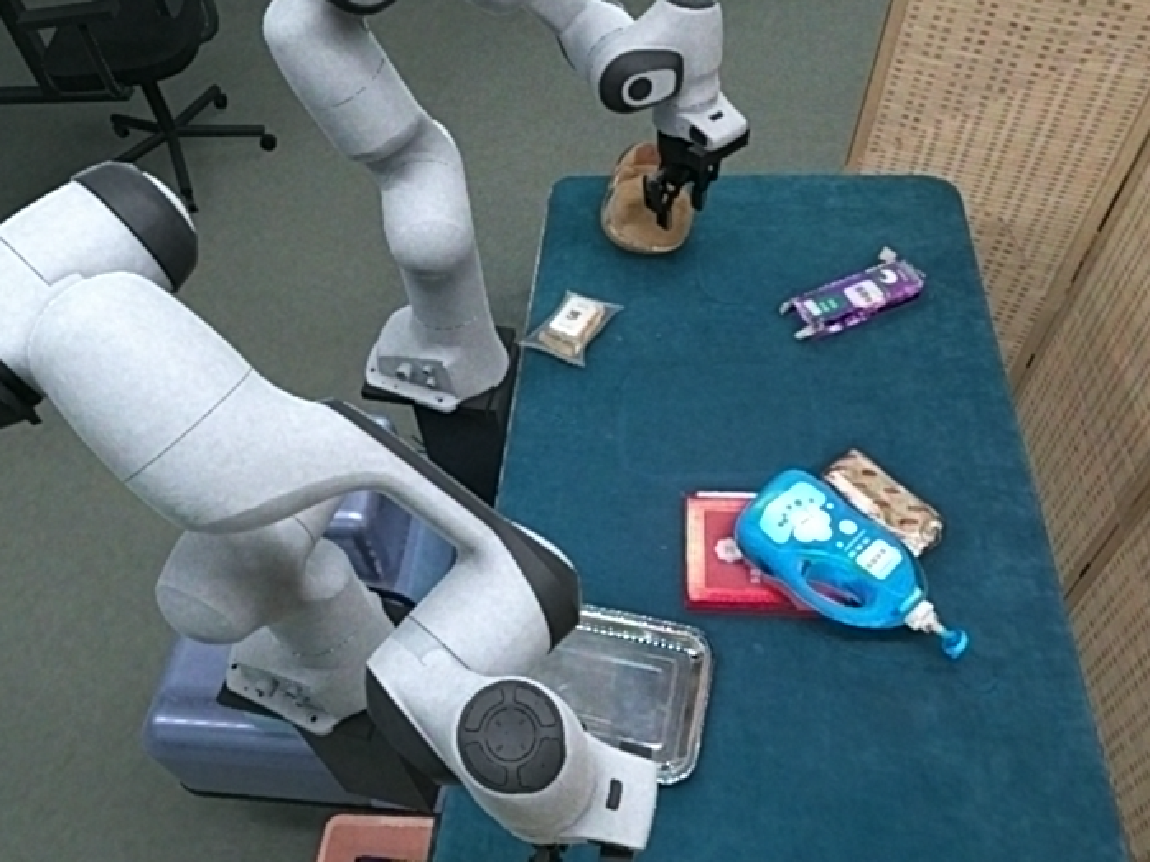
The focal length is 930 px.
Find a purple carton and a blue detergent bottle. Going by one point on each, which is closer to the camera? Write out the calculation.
Purple carton: pixel (898, 289), depth ≈ 144.0 cm
Blue detergent bottle: pixel (768, 529), depth ≈ 113.8 cm
Compare the depths: 113.8 < 144.0
Answer: blue detergent bottle
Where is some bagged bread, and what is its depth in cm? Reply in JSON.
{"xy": [574, 309], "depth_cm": 147.4}
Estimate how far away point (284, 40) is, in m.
0.982
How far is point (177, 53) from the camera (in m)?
2.734
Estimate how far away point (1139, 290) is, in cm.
155.1
